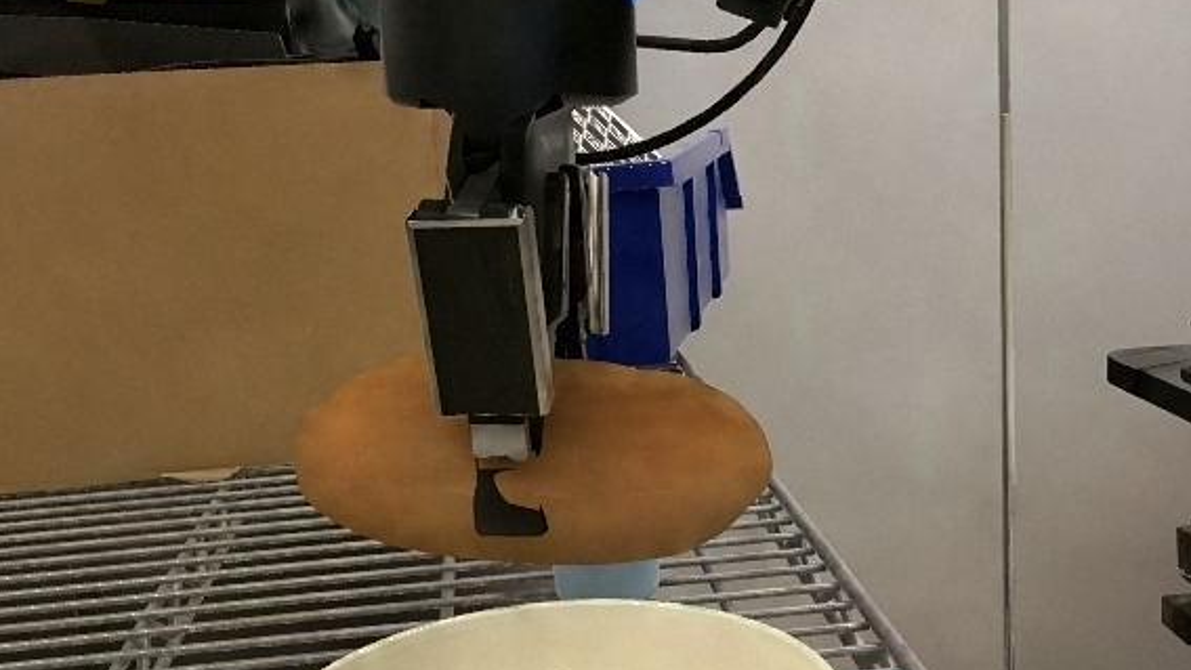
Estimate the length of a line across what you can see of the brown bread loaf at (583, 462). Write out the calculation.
Physical span ≈ 14.5 cm
Edge pixels: (292, 448), (772, 472)
Span in the image = √((772 − 292)² + (472 − 448)²) = 481 px
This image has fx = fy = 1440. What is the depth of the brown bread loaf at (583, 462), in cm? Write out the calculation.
Depth = focal length × physical span / span in the image = 1440 × 14.5 / 481 = 43.4 cm
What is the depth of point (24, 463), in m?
0.715
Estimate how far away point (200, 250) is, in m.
0.761
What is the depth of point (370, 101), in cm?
80.4
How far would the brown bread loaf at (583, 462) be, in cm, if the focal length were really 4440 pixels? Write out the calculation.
Depth = focal length × physical span / span in the image = 4440 × 14.5 / 481 = 133.8 cm
